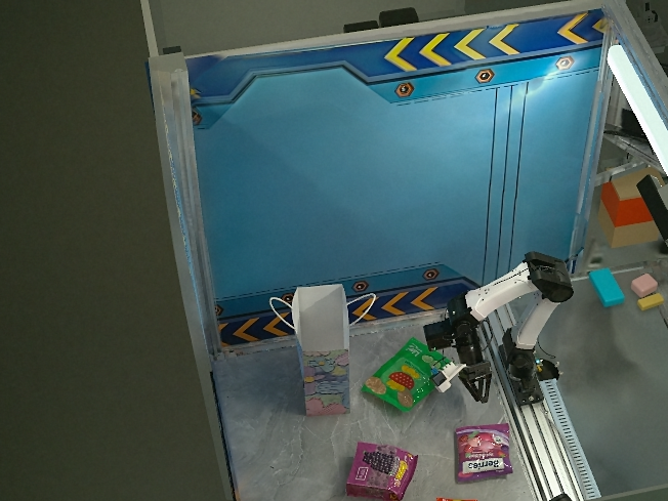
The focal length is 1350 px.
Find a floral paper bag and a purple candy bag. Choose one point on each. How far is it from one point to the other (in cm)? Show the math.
Floral paper bag: at (325, 336), depth ≈ 358.5 cm
Purple candy bag: at (489, 452), depth ≈ 337.8 cm
Offset across the image ≈ 50.5 cm
Depth offset = 358.5 - 337.8 = 20.7 cm
Total distance = sqrt(offset across the image^2 + depth offset^2) = sqrt(50.5^2 + 20.7^2) = 54.6 cm
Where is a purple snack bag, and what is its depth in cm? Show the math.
Location: (368, 469)
Edges: (352, 467), (411, 478)
Size in pixels = sqrt((411 - 352)^2 + (478 - 467)^2) = 60 px
Actual size ≈ 14.8 cm
Depth = focal length * actual size / size in pixels = 1350 * 14.8 / 60 = 333.0 cm
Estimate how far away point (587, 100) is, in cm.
333.9
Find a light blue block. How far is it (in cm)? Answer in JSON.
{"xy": [599, 279], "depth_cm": 377.2}
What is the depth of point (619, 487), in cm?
335.8
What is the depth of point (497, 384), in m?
3.583
